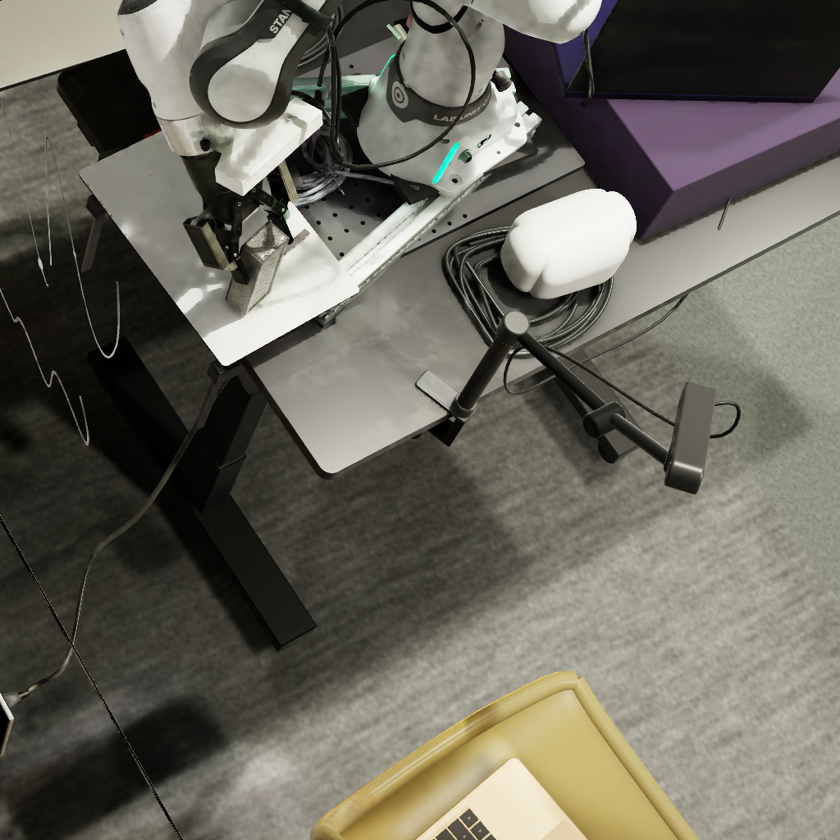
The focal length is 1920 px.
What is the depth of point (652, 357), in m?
3.533
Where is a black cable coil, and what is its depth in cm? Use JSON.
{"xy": [496, 230], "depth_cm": 242.6}
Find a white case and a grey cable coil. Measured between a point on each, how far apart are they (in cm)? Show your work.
White case: at (585, 253), depth ~ 234.2 cm
Grey cable coil: at (324, 153), depth ~ 239.3 cm
Offset in the image plane ~ 34.5 cm
Depth offset = 239.3 - 234.2 = 5.1 cm
Straight-line distance = sqrt(offset in the image plane**2 + depth offset**2) = sqrt(34.5**2 + 5.1**2) = 34.9 cm
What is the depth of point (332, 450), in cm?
223.2
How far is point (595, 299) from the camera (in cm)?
242.7
